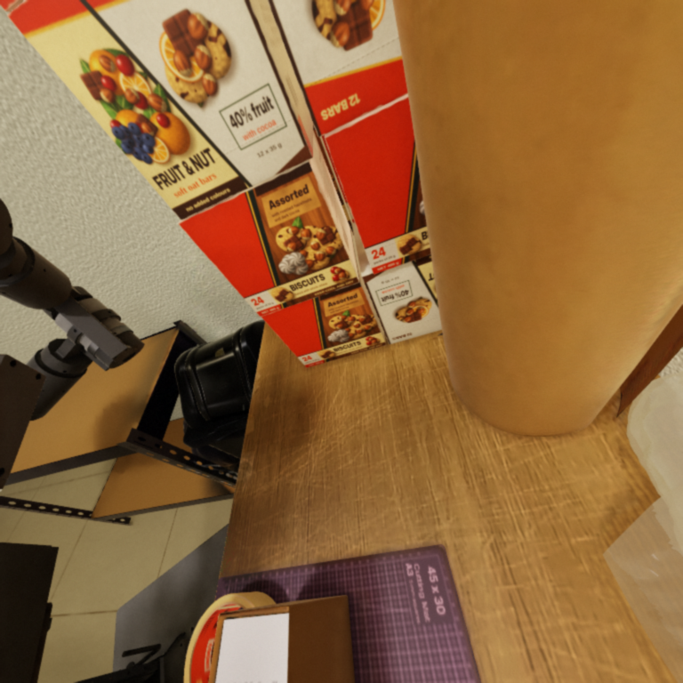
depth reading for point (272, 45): 23.4 cm.
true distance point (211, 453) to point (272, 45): 106.7 cm.
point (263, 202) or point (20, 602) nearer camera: Point (263, 202).
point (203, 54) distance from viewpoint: 21.6 cm.
